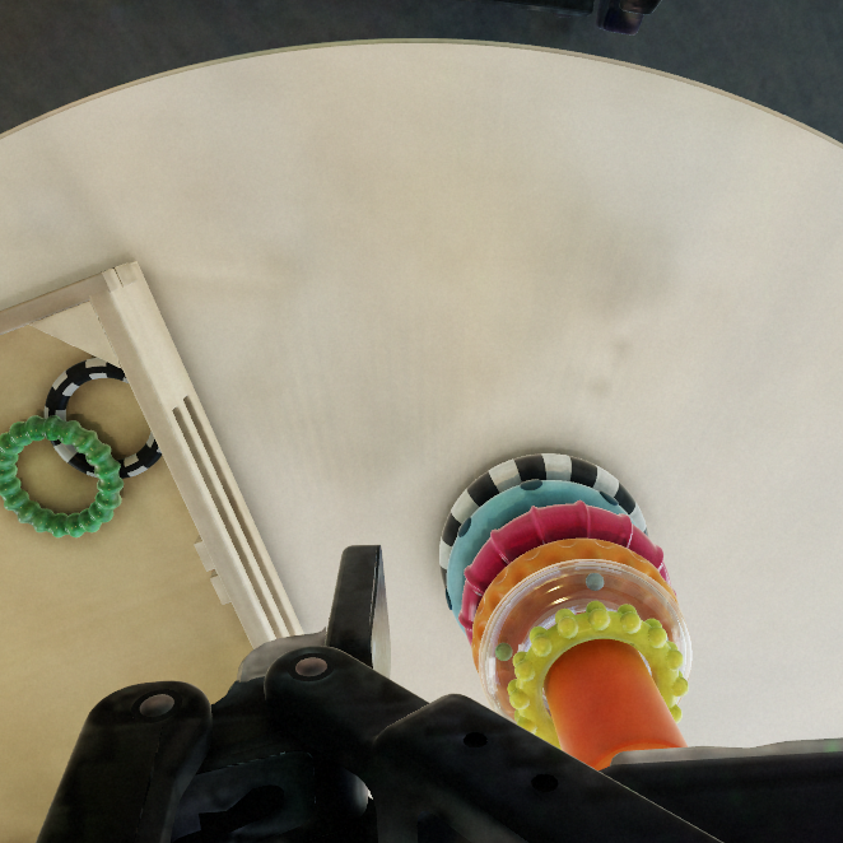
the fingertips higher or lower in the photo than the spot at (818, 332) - lower
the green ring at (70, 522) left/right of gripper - left
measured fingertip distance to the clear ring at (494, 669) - 177 millimeters
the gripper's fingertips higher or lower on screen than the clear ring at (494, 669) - higher
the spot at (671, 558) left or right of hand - right
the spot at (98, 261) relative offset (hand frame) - left: 186 millimeters, up: 29 millimeters, forward: 259 millimeters
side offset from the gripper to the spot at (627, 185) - right: 64 millimeters
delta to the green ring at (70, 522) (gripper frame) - left: 205 millimeters, down: 95 millimeters, forward: 241 millimeters
